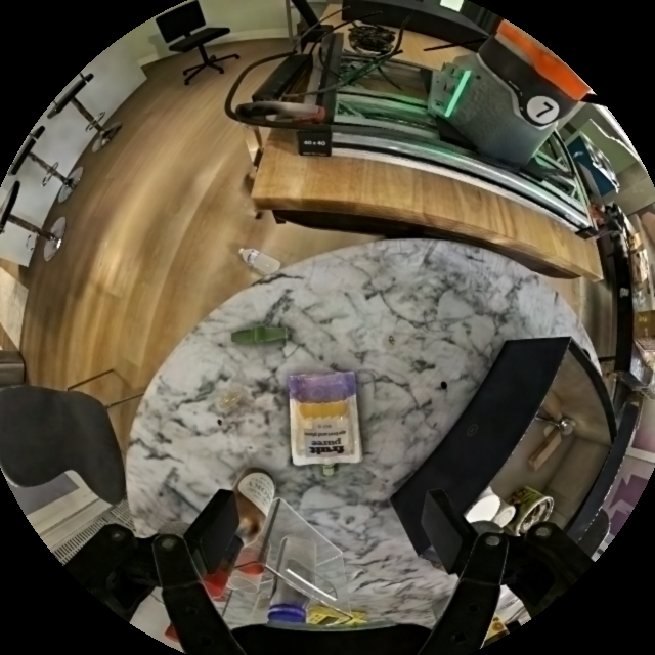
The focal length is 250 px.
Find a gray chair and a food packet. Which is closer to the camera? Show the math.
Gray chair: at (86, 437), depth: about 54.2 cm
Food packet: at (322, 430), depth: about 24.7 cm
Depths: 24.7 < 54.2
Closer: food packet
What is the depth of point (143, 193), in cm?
108.2
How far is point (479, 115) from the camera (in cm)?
16.4
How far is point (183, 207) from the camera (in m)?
1.07
